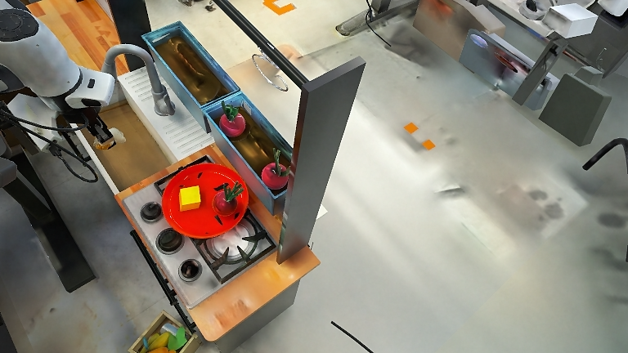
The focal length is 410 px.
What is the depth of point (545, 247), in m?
1.627
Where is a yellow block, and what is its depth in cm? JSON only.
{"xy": [191, 197], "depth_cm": 87.7}
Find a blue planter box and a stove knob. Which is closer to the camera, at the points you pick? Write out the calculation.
Blue planter box: at (182, 74), depth ≈ 94.8 cm
Stove knob: at (167, 243), depth ≈ 85.2 cm
Compare the depths: 85.2 < 94.8
Closer: stove knob
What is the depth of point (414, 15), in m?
2.314
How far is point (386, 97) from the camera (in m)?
1.957
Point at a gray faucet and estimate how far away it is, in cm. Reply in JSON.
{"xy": [110, 66], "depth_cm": 89.6}
